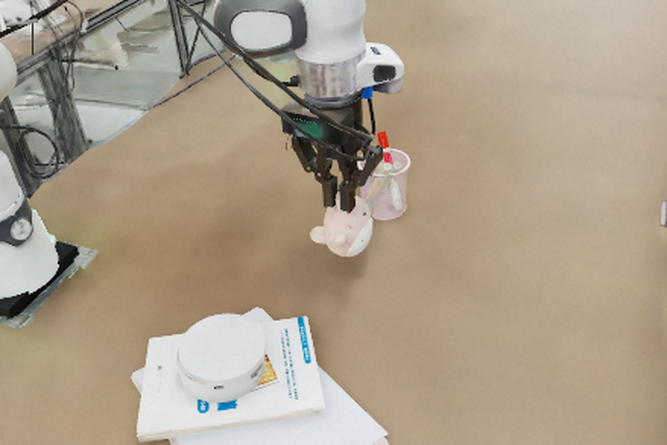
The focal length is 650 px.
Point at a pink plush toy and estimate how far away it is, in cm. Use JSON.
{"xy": [338, 237], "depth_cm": 96.2}
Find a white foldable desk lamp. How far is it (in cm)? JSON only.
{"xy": [239, 365], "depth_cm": 84.0}
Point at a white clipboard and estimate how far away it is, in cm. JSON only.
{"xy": [331, 442], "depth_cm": 80.2}
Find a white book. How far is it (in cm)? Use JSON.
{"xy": [275, 391], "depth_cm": 85.4}
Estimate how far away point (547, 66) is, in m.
1.545
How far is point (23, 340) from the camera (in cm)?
101.1
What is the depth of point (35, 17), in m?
0.847
